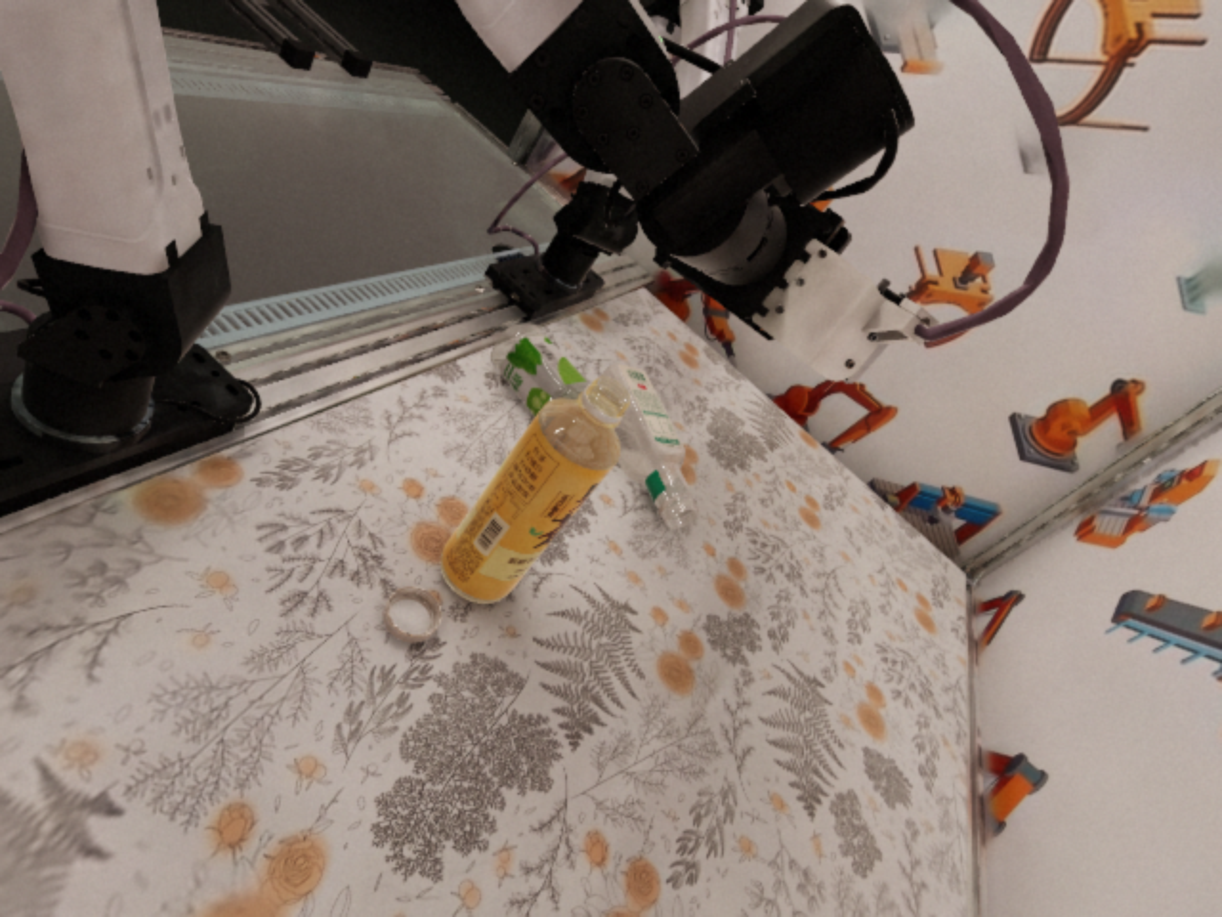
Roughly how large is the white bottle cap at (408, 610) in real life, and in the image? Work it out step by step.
Real span ≈ 4.0 cm
Edge pixels: (391, 594), (431, 633)
Span in the image = √((431 - 391)² + (633 - 594)²) = 56 px
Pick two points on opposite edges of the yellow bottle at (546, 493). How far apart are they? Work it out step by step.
Real span ≈ 6.1 cm
Edge pixels: (504, 460), (573, 515)
Span in the image = √((573 - 504)² + (515 - 460)²) = 88 px
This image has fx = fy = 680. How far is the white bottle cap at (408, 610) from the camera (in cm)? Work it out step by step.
Depth = focal length · real span / span in the image = 680 · 4.0 / 56 = 48.6 cm
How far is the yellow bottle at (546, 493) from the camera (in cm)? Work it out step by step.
Depth = focal length · real span / span in the image = 680 · 6.1 / 88 = 47.1 cm
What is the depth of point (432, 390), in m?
0.675
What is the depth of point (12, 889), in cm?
29.7
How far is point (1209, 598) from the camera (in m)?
0.716
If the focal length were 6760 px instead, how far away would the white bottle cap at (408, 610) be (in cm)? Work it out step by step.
Depth = focal length · real span / span in the image = 6760 · 4.0 / 56 = 482.9 cm
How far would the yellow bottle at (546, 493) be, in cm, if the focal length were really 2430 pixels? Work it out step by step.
Depth = focal length · real span / span in the image = 2430 · 6.1 / 88 = 168.4 cm
